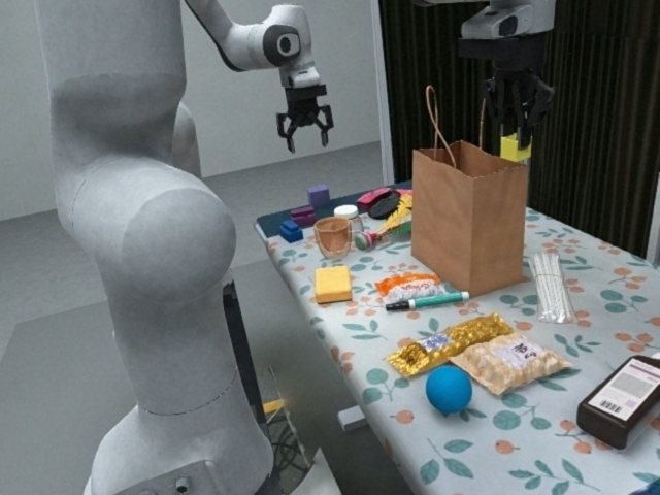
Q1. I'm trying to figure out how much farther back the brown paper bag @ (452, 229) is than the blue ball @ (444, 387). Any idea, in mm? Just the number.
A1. 275

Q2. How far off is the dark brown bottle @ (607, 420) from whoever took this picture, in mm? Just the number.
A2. 581

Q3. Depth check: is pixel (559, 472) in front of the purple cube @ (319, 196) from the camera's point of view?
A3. Yep

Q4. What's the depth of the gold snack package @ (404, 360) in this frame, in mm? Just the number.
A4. 762

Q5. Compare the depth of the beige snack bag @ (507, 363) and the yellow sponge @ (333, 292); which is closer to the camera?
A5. beige snack bag

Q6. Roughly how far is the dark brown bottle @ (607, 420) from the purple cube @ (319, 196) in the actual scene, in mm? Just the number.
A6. 955

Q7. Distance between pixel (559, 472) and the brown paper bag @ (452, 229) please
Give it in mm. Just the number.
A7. 449

